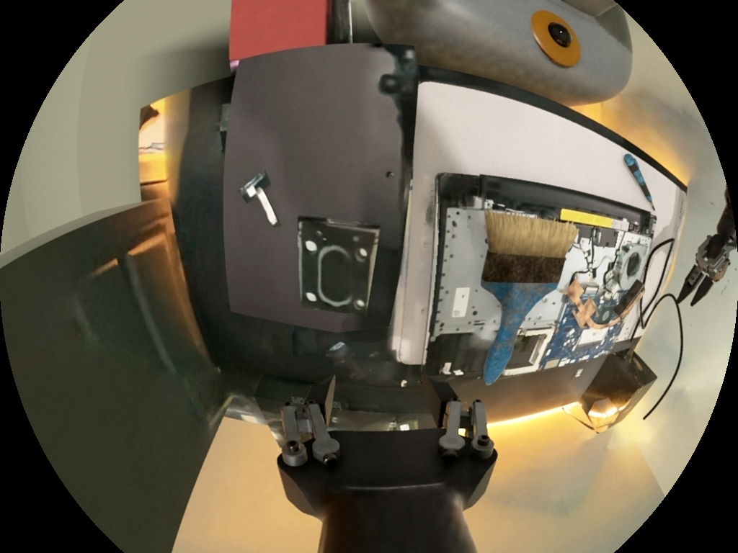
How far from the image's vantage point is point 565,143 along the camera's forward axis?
0.601ft

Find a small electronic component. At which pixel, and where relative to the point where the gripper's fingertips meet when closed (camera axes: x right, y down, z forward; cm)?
[264, 181], offset (-9.9, -16.5, -0.1)

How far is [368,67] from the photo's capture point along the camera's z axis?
16.1 cm

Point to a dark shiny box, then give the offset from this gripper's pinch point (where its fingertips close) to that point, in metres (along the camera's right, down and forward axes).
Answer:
(623, 379), offset (0.445, 0.101, 0.066)

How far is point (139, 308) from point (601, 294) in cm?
53.8

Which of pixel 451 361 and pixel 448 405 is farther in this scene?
pixel 451 361

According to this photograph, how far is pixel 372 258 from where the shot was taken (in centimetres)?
22.6

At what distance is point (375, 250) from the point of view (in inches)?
8.77

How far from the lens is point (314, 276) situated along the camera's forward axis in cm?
23.3

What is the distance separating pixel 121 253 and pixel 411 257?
0.887ft

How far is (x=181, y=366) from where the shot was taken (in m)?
0.22

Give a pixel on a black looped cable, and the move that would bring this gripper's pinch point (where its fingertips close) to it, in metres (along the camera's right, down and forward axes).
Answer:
[654, 250], offset (0.449, -0.125, 0.022)

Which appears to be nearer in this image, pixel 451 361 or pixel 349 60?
pixel 349 60

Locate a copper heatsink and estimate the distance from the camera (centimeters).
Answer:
(634, 294), 22.8 centimeters

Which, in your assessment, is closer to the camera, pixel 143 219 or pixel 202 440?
pixel 143 219

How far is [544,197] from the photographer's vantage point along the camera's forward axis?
0.20 meters

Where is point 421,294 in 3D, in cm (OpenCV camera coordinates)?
(5.3, 1.9, 25.3)

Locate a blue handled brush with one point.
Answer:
(517, 271)

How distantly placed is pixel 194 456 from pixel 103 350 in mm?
181

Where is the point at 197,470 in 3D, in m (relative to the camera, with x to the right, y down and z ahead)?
(-0.212, 0.241, 0.199)

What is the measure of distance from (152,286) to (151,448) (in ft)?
0.54

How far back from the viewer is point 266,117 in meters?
0.18

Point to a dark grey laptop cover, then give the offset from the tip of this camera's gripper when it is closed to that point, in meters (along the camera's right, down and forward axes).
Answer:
[286,124], offset (-0.078, -0.211, -0.018)
